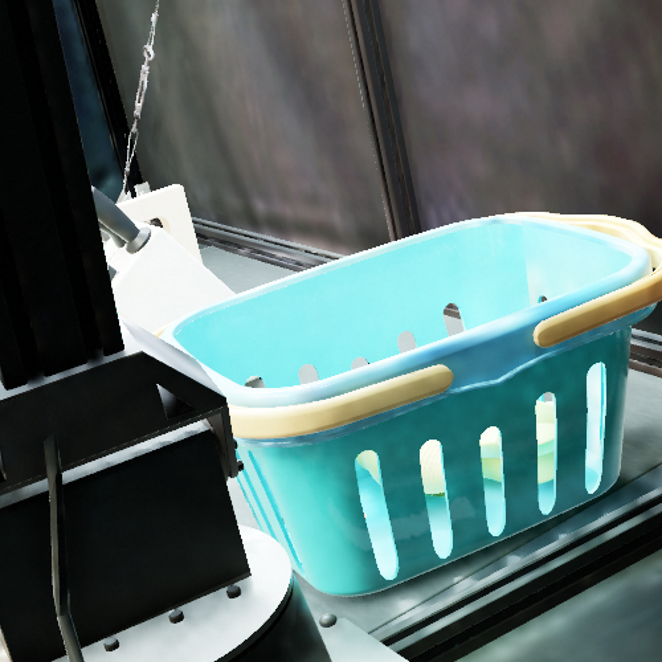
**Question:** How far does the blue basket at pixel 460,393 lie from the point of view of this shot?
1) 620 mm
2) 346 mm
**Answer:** 1

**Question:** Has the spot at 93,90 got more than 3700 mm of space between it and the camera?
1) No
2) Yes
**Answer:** 1

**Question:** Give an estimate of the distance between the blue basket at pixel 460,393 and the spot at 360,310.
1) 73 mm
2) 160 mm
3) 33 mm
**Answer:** 2

